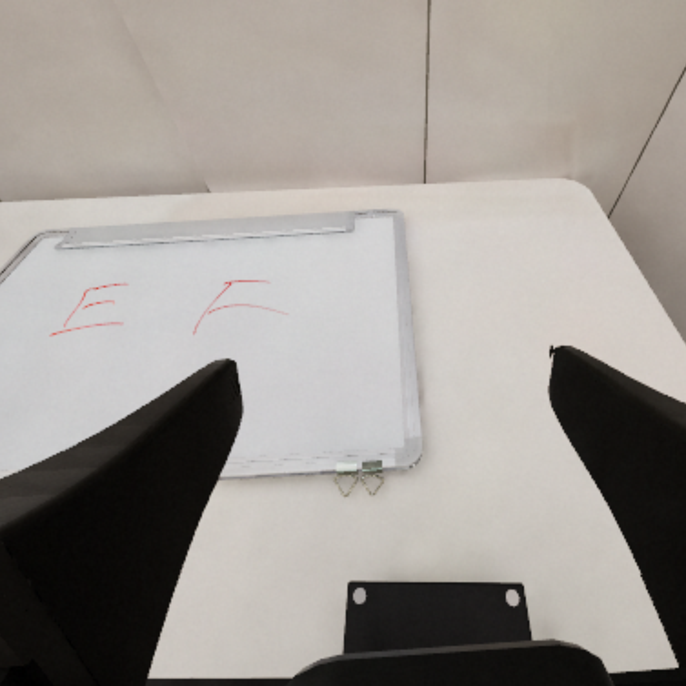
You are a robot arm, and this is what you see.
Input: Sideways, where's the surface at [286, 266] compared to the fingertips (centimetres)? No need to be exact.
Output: 14 to the left
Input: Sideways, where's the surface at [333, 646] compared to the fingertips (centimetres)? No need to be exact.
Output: 5 to the left
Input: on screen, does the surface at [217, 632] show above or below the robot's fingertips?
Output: below
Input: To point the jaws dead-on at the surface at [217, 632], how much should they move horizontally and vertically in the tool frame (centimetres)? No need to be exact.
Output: 13 to the left, 27 down
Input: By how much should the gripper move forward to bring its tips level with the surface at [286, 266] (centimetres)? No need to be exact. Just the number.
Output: 40
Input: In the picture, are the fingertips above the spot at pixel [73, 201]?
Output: no
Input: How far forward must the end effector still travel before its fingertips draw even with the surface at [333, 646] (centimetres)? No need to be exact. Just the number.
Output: 5
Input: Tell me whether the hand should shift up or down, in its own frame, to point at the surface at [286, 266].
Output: down
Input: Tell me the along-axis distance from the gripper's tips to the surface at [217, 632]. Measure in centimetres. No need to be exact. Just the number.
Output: 6
